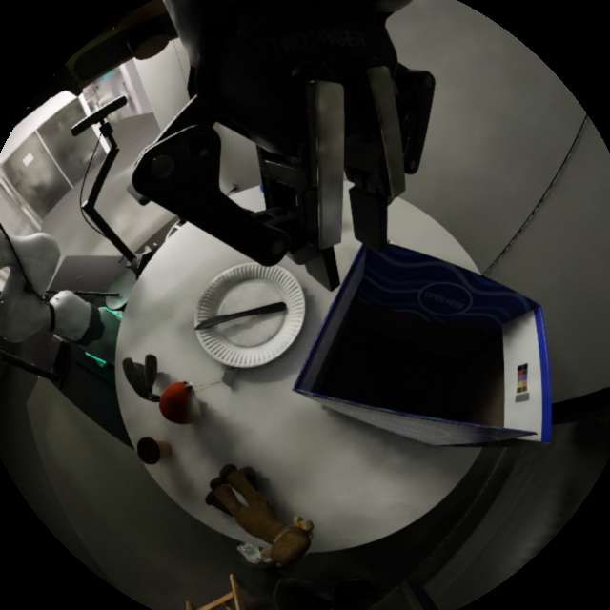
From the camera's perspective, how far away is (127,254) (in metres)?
0.671

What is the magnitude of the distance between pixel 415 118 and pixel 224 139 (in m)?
1.651

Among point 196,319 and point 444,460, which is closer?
point 444,460

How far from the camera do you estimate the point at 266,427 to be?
1.168 ft

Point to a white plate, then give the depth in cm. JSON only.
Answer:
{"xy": [249, 344], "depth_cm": 42.3}

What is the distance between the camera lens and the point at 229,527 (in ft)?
0.876

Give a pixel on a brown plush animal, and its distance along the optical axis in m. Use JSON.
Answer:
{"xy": [262, 518], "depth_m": 0.206}

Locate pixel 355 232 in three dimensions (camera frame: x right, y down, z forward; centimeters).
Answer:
(3.1, -4.6, 14.0)

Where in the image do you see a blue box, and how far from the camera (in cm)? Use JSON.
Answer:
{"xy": [462, 382], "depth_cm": 32.5}

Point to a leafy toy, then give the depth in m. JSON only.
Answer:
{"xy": [178, 398], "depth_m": 0.316}

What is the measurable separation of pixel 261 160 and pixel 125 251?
0.862 m

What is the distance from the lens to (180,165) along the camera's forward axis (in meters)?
0.043

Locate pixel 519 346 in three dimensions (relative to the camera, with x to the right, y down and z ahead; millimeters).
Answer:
(257, 50, 195)

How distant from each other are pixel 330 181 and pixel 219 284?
451mm

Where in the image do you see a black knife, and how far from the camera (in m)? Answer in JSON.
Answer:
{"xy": [273, 306], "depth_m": 0.451}

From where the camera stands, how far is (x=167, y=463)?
322 mm

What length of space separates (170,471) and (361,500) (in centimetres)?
35.1

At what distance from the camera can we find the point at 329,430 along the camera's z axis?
0.348m

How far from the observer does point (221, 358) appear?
0.397m

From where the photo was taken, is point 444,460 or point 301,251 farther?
point 444,460

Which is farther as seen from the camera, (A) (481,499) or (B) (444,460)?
(A) (481,499)

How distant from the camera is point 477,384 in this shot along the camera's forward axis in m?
0.279
